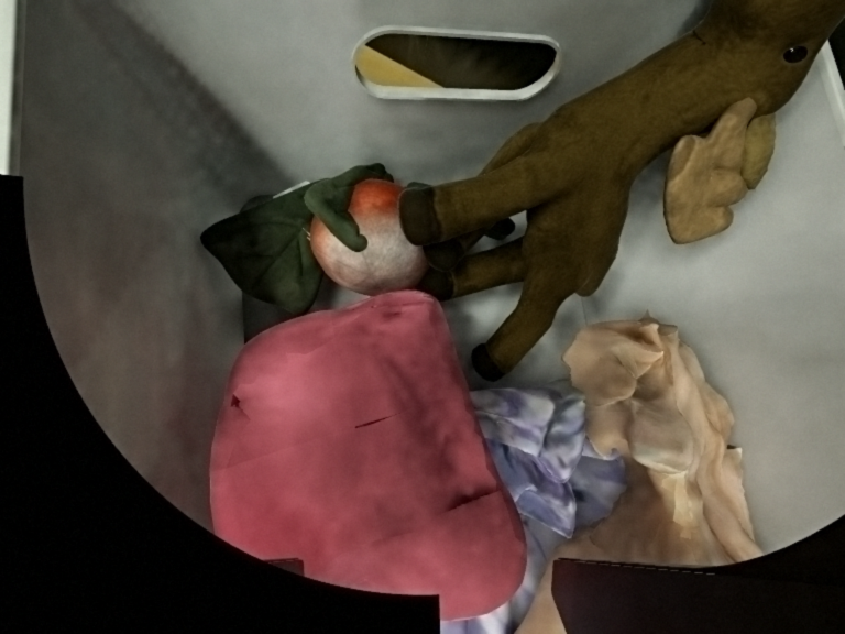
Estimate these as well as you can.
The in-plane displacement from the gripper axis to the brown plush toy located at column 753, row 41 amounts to 0.123 m right and 0.173 m up.
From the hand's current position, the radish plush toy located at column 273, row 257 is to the left.
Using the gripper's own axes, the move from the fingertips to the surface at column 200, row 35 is 0.089 m left, 0.179 m up and 0.066 m forward.
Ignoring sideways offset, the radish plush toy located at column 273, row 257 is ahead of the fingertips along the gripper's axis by 0.109 m.
